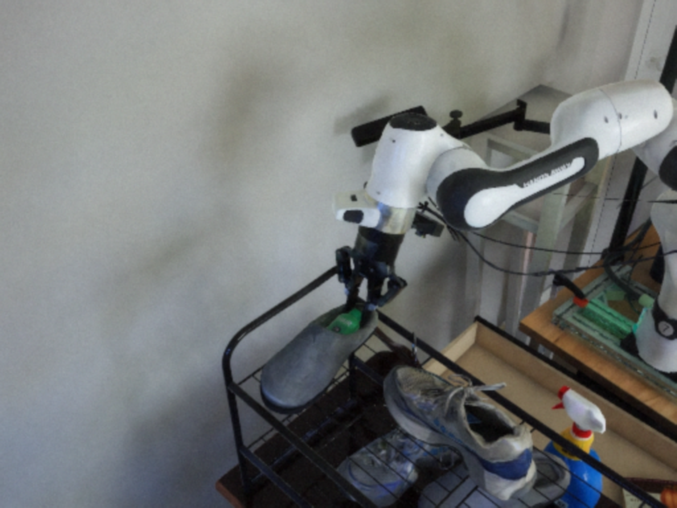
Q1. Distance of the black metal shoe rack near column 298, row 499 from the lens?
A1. 1.33 metres

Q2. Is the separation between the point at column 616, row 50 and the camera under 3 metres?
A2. yep

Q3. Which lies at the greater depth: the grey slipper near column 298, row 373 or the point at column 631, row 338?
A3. the point at column 631, row 338

